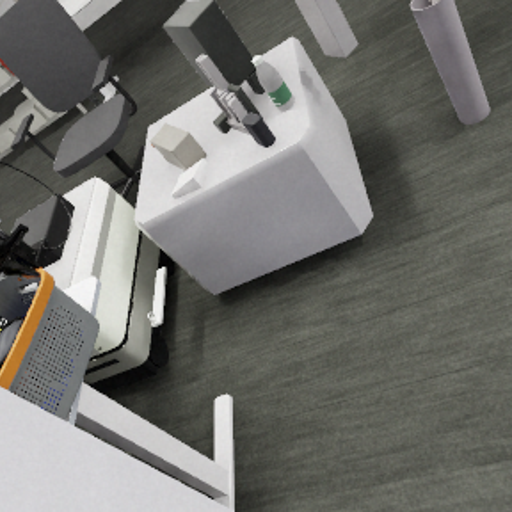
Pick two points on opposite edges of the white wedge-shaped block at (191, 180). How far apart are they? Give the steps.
True size ≈ 15.6 cm
Opposite edges: (171, 195), (209, 167)
Size in the image = √((209 - 171)² + (195 - 167)²) = 47 px
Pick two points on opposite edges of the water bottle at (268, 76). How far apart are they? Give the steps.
True size ≈ 19.4 cm
Opposite edges: (255, 57), (289, 108)
Size in the image = √((289 - 255)² + (108 - 57)²) = 61 px
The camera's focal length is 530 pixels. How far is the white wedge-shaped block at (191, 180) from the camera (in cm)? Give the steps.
Depth = focal length × true size / size in the image = 530 × 15.6 / 47 = 175.9 cm
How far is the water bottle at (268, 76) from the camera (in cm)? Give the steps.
Depth = focal length × true size / size in the image = 530 × 19.4 / 61 = 168.6 cm
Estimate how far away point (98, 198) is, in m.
2.133
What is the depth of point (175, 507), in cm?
118.2
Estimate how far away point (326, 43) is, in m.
1.676
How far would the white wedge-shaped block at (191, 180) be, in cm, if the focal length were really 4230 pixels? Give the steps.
Depth = focal length × true size / size in the image = 4230 × 15.6 / 47 = 1404.0 cm
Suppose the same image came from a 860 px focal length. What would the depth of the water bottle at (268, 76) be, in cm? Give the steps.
Depth = focal length × true size / size in the image = 860 × 19.4 / 61 = 273.5 cm
